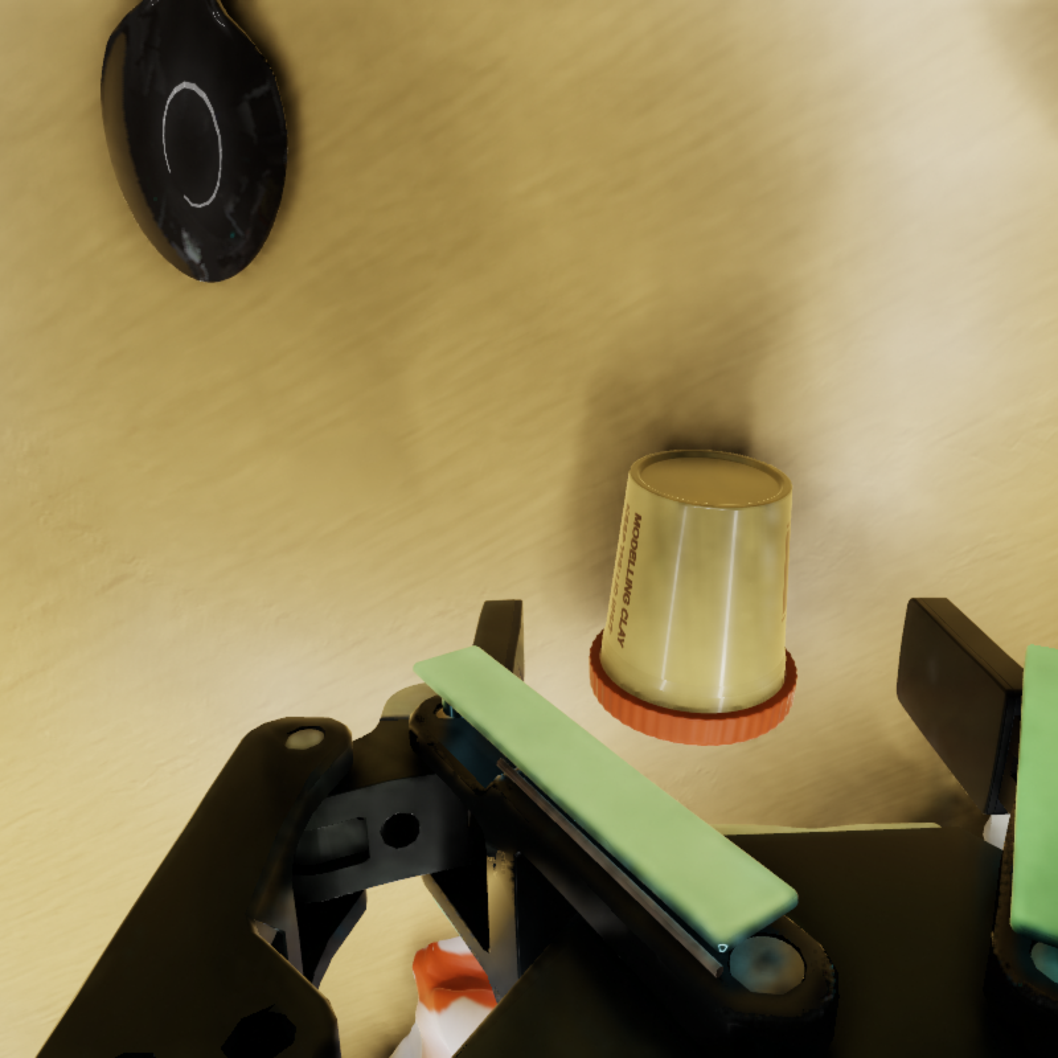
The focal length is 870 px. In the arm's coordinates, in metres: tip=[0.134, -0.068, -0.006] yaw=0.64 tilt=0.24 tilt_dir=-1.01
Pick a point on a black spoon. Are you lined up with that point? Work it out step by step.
Black spoon: at (200, 65)
Spot straight below the gripper: (696, 585)
Error right in the image ≈ -0.094 m
Error up in the image ≈ 0.093 m
Image right, in the arm's axes = (cos(yaw), sin(yaw)) = (cos(0.64), sin(0.64)) = (0.802, 0.597)
Image up, in the arm's axes = (-sin(yaw), cos(yaw)) = (-0.597, 0.802)
Move = error right × image right + error up × image up = -0.094 × (0.802, 0.597) + 0.093 × (-0.597, 0.802) = (-0.131, 0.018) m
New position = tip + move = (0.134, -0.068) + (-0.131, 0.018) = (0.003, -0.050) m
Length of the move = √((-0.131)² + 0.018²) = 0.132 m
Lined up (within 0.02 m)? 0.132 ≥ 0.02, so no
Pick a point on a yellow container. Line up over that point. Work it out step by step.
Yellow container: at (698, 520)
Spot straight below the gripper: (696, 585)
Error right in the image ≈ -0.001 m
Error up in the image ≈ 0.014 m
Image right, in the arm's axes = (cos(yaw), sin(yaw)) = (cos(0.64), sin(0.64)) = (0.802, 0.597)
Image up, in the arm's axes = (-sin(yaw), cos(yaw)) = (-0.597, 0.802)
Move = error right × image right + error up × image up = -0.001 × (0.802, 0.597) + 0.014 × (-0.597, 0.802) = (-0.009, 0.011) m
New position = tip + move = (0.134, -0.068) + (-0.009, 0.011) = (0.125, -0.057) m
Length of the move = √((-0.009)² + 0.011²) = 0.014 m
Lined up before the move (within 0.02 m)? 0.014 < 0.02, so yes
